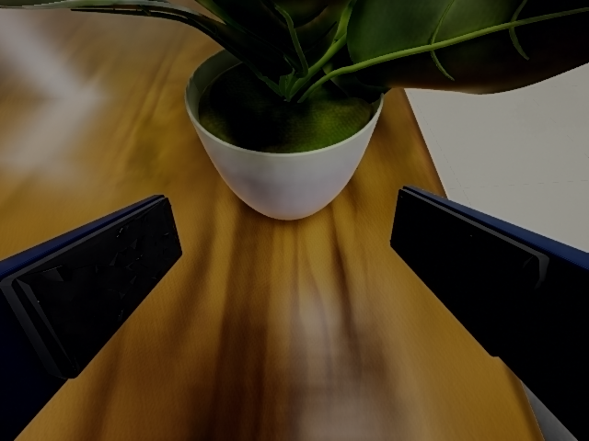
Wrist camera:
Tell me whether the jaws would still fall short of the surface at (229, 206) once pushed 3 centimetres along their axis. True or false?
Answer:
True
Quick sanity check: is the surface at (282, 113) closer than 7 centimetres to the end effector tips? True or false?
Answer:
True
Tell me whether the jaws would still fall short of the surface at (85, 123) once pushed 30 centimetres along their axis. True or false?
Answer:
False
